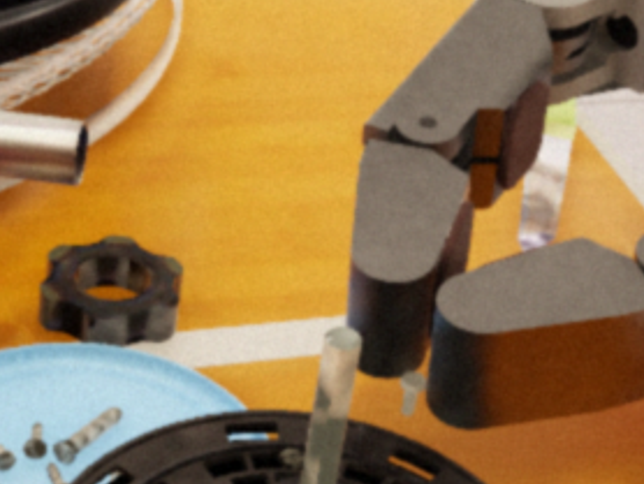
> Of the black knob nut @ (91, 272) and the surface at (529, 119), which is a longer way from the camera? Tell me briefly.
The black knob nut @ (91, 272), I'd say.
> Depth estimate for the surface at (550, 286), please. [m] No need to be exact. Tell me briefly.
0.40 m.
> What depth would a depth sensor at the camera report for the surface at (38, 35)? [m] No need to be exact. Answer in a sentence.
I'd estimate 0.63 m.
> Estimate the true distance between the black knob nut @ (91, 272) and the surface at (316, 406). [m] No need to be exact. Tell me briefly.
Estimated: 0.28 m.
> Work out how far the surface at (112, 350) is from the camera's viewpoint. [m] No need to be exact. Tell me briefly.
0.60 m from the camera.
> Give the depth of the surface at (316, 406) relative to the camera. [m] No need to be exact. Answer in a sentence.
That's 0.37 m.
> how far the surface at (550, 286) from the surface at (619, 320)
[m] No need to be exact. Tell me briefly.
Looks like 0.02 m.
